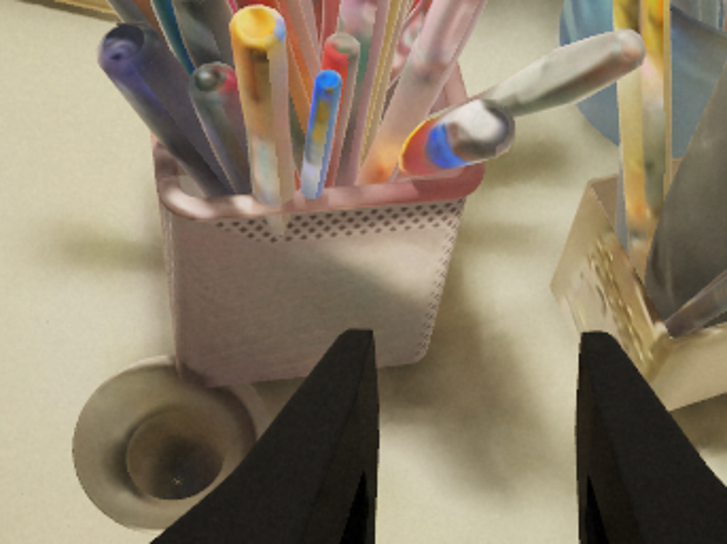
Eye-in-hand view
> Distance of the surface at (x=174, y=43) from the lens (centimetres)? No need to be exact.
30 centimetres.
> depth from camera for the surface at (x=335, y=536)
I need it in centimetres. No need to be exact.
I'd say 11 centimetres.
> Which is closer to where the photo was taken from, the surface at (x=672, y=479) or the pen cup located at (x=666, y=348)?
The surface at (x=672, y=479) is nearer the lens.
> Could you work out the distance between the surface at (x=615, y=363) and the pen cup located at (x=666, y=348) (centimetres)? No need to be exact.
Close to 24 centimetres.
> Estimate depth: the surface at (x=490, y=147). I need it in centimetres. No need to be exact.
27 centimetres, roughly.
